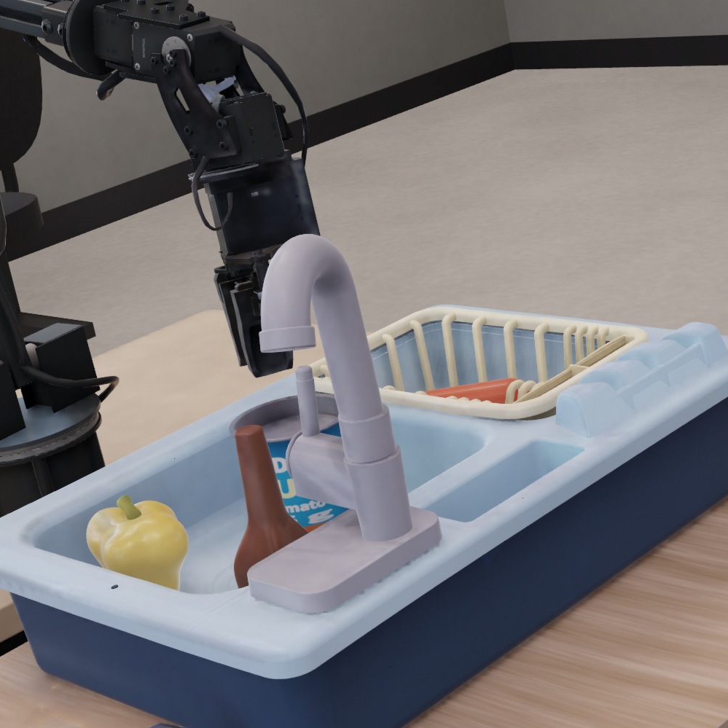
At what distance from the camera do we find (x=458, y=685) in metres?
0.84

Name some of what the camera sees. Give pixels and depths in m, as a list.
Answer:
- toy faucet knob (302, 376): 0.816 m
- grey toy faucet spout (328, 285): 0.756 m
- yellow dish rack (525, 409): 0.937 m

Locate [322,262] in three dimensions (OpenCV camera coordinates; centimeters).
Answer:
(-1.7, -4.2, 73.0)

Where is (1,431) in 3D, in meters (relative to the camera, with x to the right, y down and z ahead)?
(-0.234, 0.044, 1.136)

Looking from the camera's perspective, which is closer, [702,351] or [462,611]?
[462,611]

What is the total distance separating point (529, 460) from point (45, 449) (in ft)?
1.19

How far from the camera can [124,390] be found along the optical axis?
1.49 meters

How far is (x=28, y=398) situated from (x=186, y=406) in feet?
0.80

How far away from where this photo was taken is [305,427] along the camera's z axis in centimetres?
82.3

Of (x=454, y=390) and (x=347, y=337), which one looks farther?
(x=454, y=390)

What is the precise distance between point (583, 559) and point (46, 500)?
0.960 feet

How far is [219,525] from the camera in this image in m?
1.02

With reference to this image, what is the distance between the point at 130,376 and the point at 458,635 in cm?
73.8

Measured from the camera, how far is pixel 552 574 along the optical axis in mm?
880

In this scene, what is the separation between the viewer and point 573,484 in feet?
2.84

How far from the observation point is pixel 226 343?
155.9 centimetres

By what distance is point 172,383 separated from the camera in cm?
147.9

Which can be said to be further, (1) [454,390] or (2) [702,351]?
(1) [454,390]
